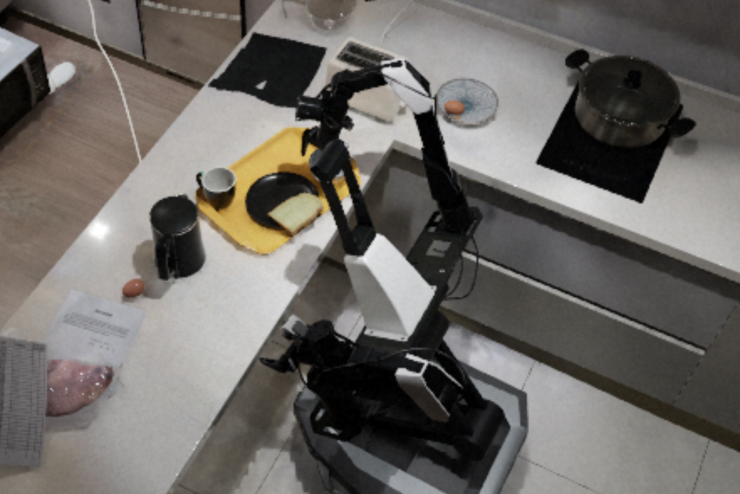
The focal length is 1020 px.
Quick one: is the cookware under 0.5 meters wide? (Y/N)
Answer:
Y
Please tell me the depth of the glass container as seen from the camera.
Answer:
3.23 meters
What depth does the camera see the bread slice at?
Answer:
2.71 meters
